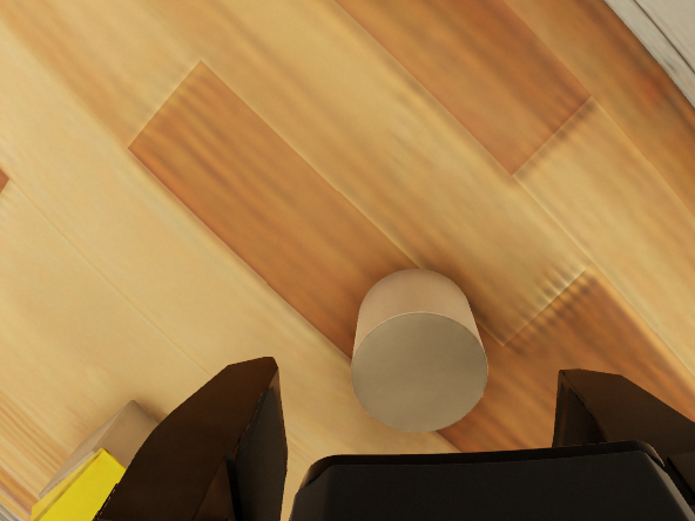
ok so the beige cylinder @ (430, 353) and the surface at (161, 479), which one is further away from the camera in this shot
beige cylinder @ (430, 353)
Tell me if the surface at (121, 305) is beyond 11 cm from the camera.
yes
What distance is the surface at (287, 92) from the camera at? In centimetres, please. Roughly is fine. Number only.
14
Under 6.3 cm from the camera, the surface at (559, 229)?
no
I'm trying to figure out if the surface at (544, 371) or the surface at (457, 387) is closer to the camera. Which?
surface at (457, 387)
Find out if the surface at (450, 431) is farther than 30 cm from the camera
no
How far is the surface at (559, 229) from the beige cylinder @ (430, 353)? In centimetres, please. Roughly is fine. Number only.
5
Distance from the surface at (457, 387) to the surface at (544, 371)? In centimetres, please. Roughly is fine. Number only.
4
